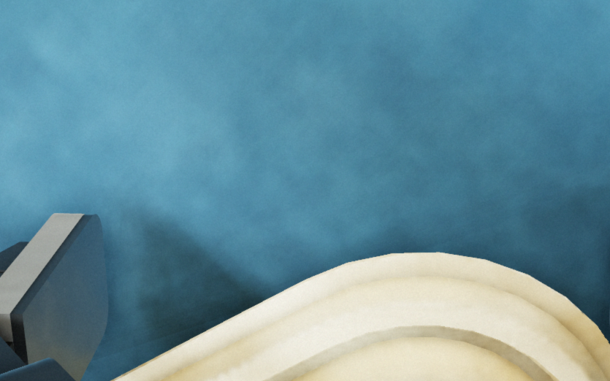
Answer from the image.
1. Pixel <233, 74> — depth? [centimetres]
The range from the camera to pixel <233, 74> is 15.8 centimetres.
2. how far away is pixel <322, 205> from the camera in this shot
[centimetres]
Relative to the camera, pixel <322, 205> sits at a depth of 16.6 centimetres.
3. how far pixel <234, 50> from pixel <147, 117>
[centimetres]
The direct distance between pixel <234, 50> and pixel <147, 117> works out to 2.0 centimetres.
